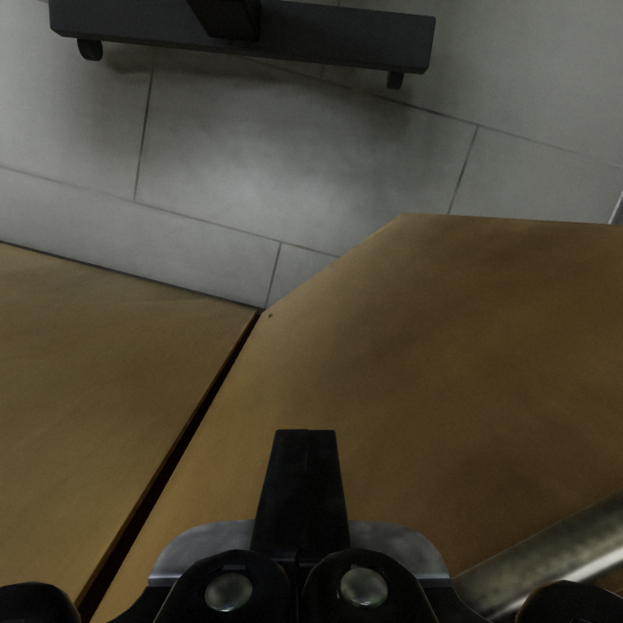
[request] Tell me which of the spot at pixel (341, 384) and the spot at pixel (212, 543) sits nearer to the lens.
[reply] Comparing the spot at pixel (341, 384) and the spot at pixel (212, 543), the smaller distance from the camera belongs to the spot at pixel (212, 543).
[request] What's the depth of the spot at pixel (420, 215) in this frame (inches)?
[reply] In this image, the depth of the spot at pixel (420, 215) is roughly 21.2 inches.
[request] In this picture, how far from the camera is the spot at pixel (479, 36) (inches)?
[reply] The distance from the camera to the spot at pixel (479, 36) is 28.1 inches.
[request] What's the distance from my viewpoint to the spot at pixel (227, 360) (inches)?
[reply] The spot at pixel (227, 360) sits 19.9 inches from the camera.
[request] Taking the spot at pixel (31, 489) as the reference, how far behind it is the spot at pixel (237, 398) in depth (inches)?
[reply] The difference in camera distance, the spot at pixel (237, 398) minus the spot at pixel (31, 489), is 4.1 inches.
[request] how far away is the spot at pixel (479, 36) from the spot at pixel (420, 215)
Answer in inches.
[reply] The vector from the spot at pixel (420, 215) to the spot at pixel (479, 36) has a length of 16.8 inches.
